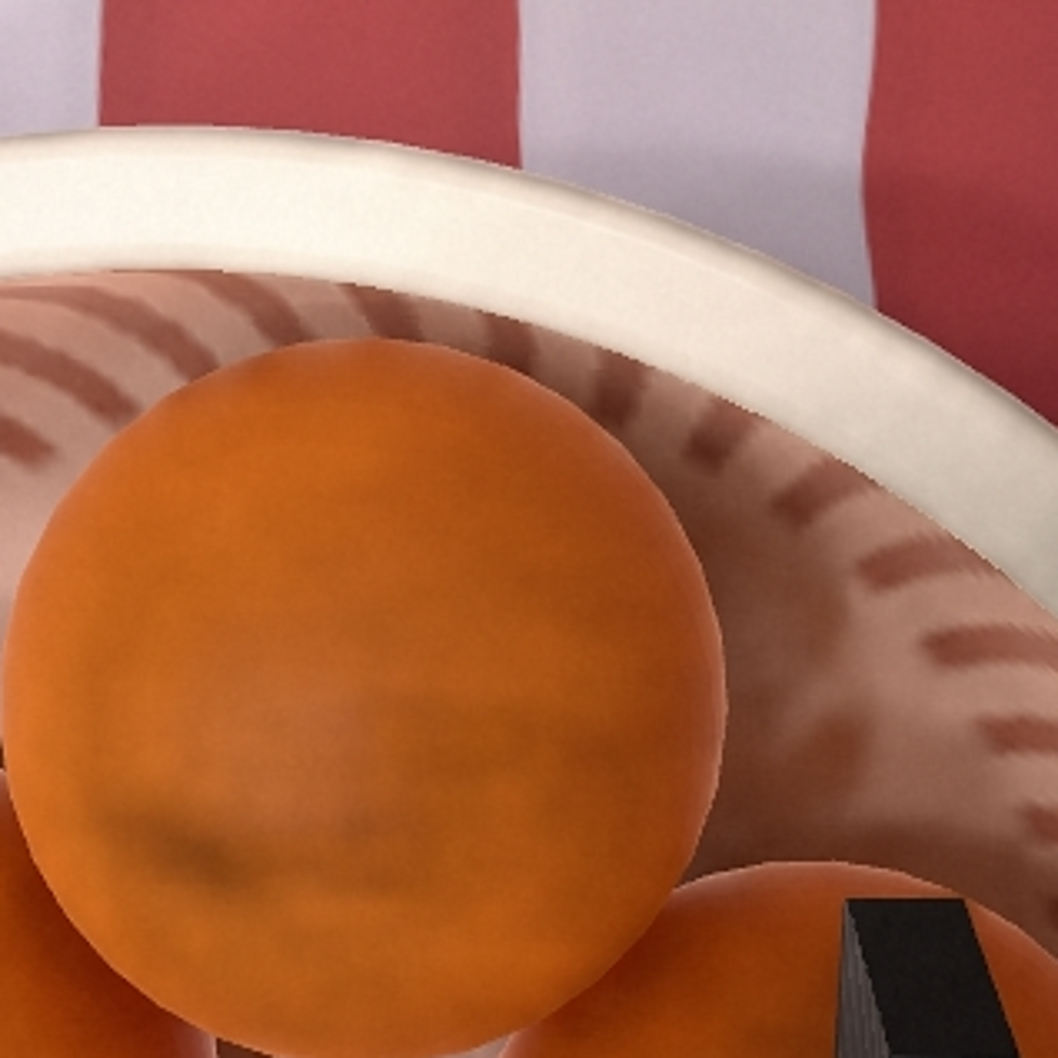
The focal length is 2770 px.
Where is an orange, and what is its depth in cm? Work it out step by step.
Pixel: (304, 810)
Edge pixels: (201, 1027), (527, 376)
Size in pixels = √((527 - 201)² + (1027 - 376)²) = 728 px
Physical size ≈ 5.8 cm
Depth = focal length × physical size / size in pixels = 2770 × 5.8 / 728 = 22.1 cm
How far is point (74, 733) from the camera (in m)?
0.215
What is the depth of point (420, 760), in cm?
20.6
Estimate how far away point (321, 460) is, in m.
0.213
